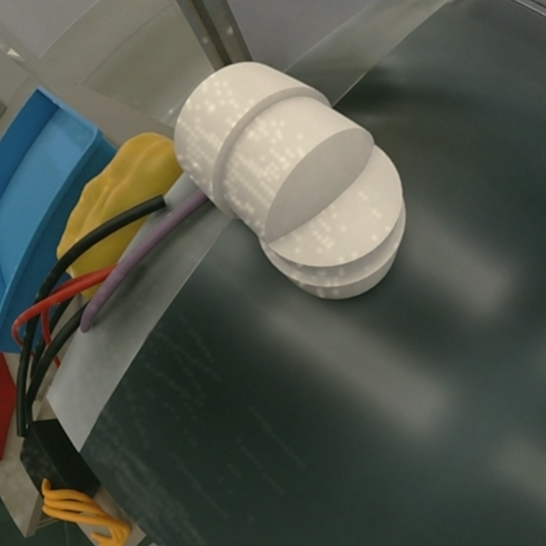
the white cylindrical joint at 244,154 to the spot at 78,405 dist:
16 centimetres
the spot at 78,405 depth from viewpoint:
13 centimetres
the white cylindrical joint at 244,154 camera depth:
7 centimetres
